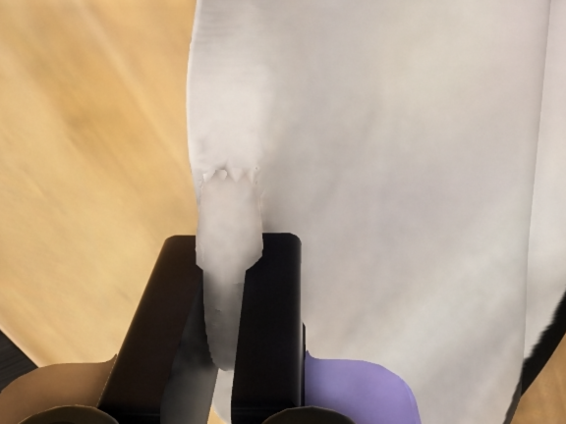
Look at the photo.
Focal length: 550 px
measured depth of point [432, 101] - 123 millimeters
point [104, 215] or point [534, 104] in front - point [534, 104]
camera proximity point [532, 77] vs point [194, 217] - point [532, 77]
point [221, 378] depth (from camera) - 108 millimeters
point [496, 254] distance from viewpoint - 167 millimeters
